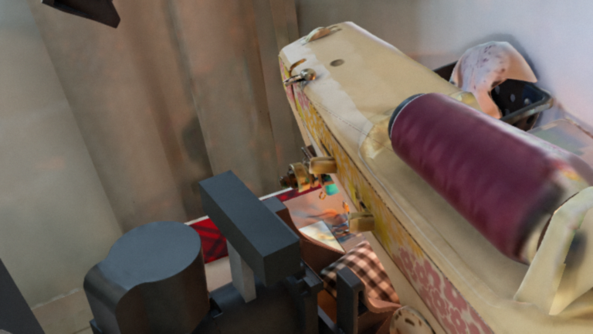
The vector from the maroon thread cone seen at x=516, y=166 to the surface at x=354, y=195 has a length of 13.7 cm.
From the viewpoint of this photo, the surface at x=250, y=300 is 41.4 cm away.
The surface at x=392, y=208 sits 32.4 cm from the camera.
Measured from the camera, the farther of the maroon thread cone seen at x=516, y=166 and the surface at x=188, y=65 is the surface at x=188, y=65.
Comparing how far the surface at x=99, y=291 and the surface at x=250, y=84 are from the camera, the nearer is the surface at x=99, y=291.
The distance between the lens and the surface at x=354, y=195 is 38.5 cm.
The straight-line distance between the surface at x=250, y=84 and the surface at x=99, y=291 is 100.2 cm.
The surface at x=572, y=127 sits 66.8 cm from the camera.
